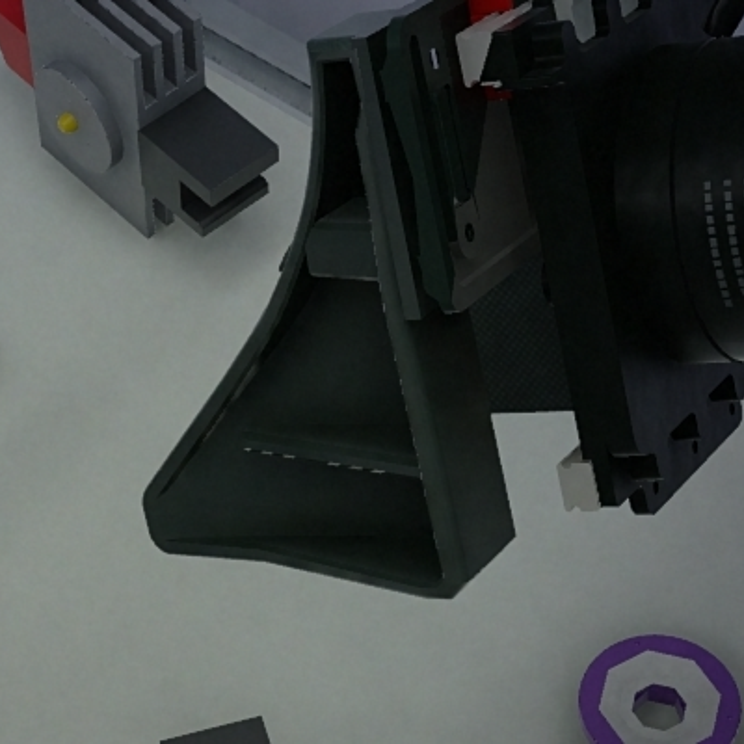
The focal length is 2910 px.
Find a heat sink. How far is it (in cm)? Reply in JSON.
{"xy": [144, 53], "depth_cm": 82.7}
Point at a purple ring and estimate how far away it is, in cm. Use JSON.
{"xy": [614, 672], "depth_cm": 76.5}
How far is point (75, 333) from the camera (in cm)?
85.9
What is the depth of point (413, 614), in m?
0.793
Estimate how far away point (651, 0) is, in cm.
51.1
